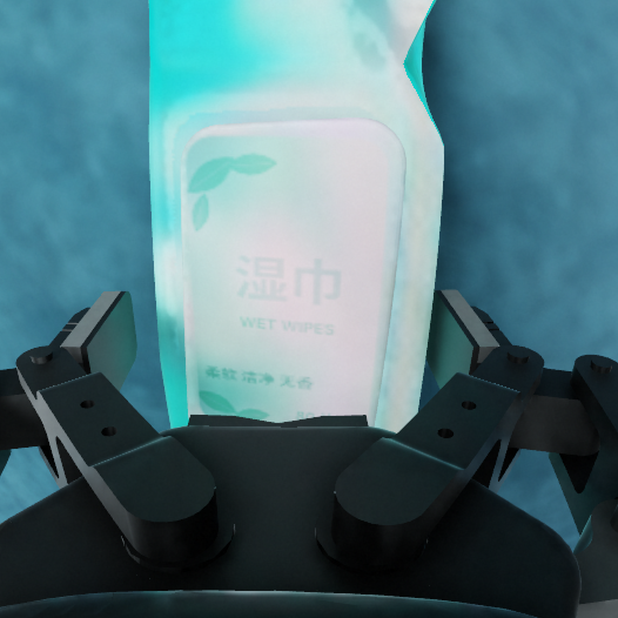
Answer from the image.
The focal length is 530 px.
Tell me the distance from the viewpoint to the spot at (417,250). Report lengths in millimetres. ~132 mm
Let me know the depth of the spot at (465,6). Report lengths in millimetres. ~142 mm
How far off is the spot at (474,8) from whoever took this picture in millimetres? ~142 mm
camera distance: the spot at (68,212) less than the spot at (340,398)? No
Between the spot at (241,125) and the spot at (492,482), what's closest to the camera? The spot at (492,482)
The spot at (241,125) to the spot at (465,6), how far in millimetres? ~85 mm
